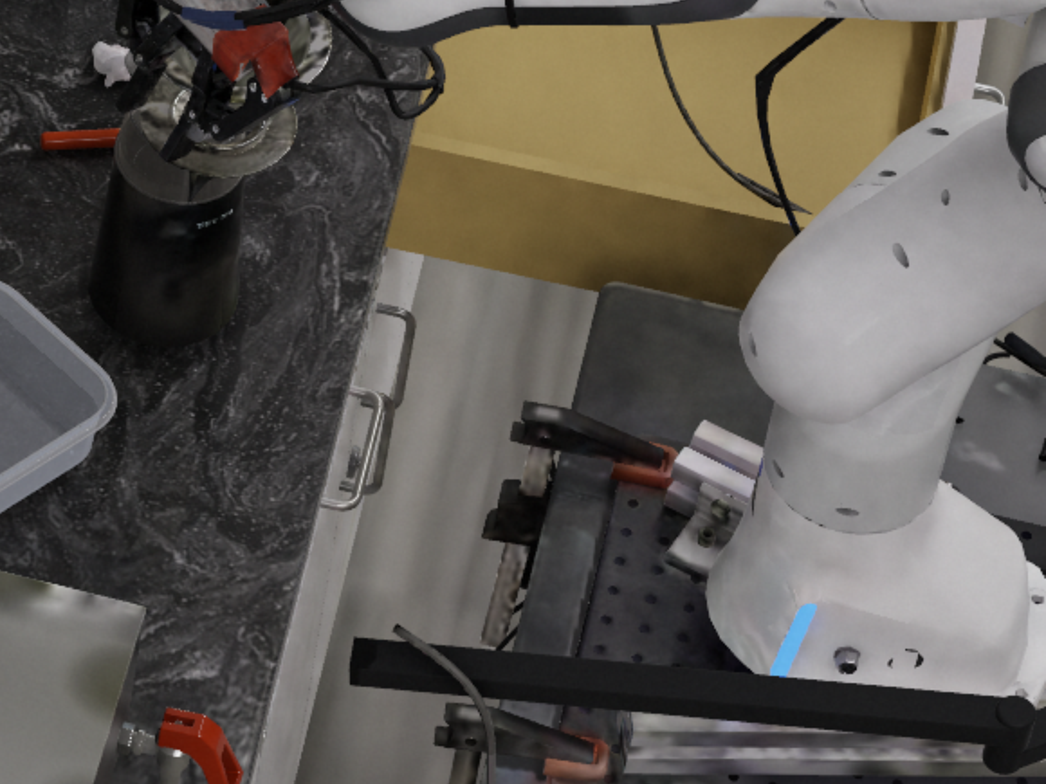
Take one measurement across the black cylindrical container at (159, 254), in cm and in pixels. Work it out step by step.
Real size: about 9.4 cm
Edge pixels: (95, 245), (239, 267)
Size in the image = sqrt((239 - 95)^2 + (267 - 245)^2) = 146 px
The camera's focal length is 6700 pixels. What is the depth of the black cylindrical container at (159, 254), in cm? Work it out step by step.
Depth = focal length * real size / size in the image = 6700 * 9.4 / 146 = 431.4 cm
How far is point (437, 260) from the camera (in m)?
5.586
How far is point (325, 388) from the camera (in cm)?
432.5
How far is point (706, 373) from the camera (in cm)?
449.9
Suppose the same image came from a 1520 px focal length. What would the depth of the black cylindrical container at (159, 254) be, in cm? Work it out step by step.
Depth = focal length * real size / size in the image = 1520 * 9.4 / 146 = 97.9 cm
